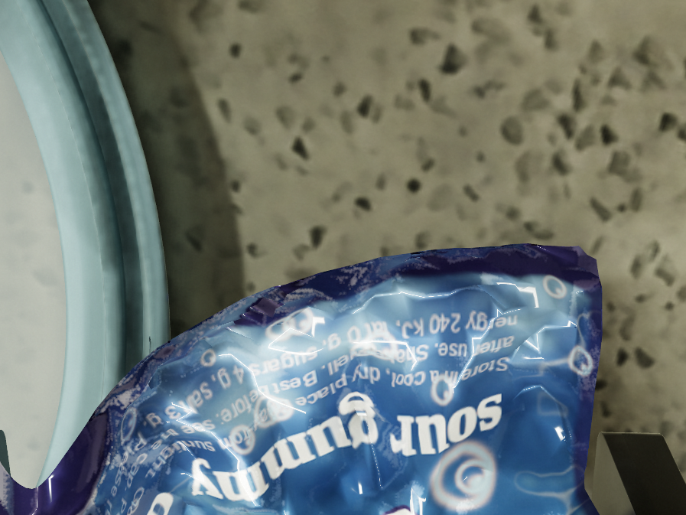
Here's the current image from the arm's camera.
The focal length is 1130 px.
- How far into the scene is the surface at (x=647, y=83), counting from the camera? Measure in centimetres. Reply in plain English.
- From the lens, the surface at (x=647, y=83) is about 16.3 centimeters away.
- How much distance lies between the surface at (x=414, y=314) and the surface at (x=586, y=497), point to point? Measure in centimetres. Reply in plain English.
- The distance separating the surface at (x=414, y=314) and the surface at (x=586, y=497) is roughly 2.8 centimeters.
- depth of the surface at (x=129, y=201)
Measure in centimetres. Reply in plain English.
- The z-distance from the camera to the surface at (x=129, y=201) is 16.2 centimeters.
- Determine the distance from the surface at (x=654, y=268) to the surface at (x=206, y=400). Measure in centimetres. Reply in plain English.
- Going straight from the surface at (x=654, y=268) to the surface at (x=206, y=400) covers 8.5 centimeters.
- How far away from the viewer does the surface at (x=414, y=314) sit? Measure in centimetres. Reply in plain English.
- The camera is separated from the surface at (x=414, y=314) by 11.6 centimeters.
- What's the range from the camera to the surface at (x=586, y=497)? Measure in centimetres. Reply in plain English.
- The surface at (x=586, y=497) appears at a camera distance of 12.2 centimeters.
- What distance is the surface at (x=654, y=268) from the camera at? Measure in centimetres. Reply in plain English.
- The camera sees the surface at (x=654, y=268) at a depth of 17.3 centimeters.
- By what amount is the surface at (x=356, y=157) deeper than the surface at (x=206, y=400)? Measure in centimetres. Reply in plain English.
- The distance from the camera to the surface at (x=356, y=157) exceeds that to the surface at (x=206, y=400) by 5.2 centimeters.
